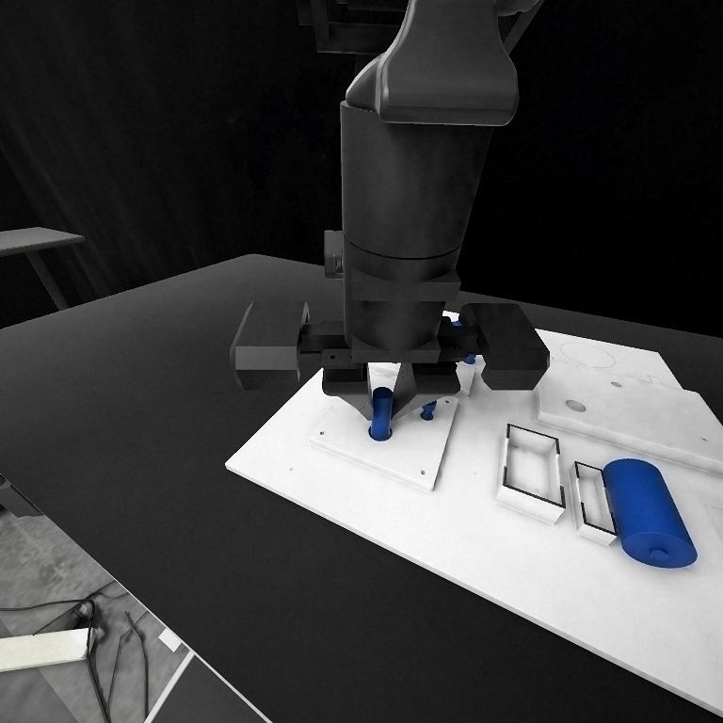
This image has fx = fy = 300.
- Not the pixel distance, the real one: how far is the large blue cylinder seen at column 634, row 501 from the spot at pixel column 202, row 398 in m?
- The distance separating the large blue cylinder seen at column 634, row 501 and the spot at pixel column 202, row 398 is roughly 0.368 m.
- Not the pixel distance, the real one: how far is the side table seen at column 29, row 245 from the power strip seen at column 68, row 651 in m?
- The distance separating the side table seen at column 29, row 245 and the power strip seen at column 68, row 651 is roughly 1.327 m.
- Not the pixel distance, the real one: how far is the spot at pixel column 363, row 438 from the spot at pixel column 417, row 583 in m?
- The distance separating the spot at pixel column 363, row 438 and the spot at pixel column 417, row 583 is roughly 0.107 m.
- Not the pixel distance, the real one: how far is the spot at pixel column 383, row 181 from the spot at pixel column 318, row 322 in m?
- The distance separating the spot at pixel column 383, row 181 and the spot at pixel column 318, row 322 is roughly 0.369 m.
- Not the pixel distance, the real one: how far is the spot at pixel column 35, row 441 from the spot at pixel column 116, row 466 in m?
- The distance separating the spot at pixel column 35, row 441 and the spot at pixel column 116, row 466 is roughly 0.092 m.
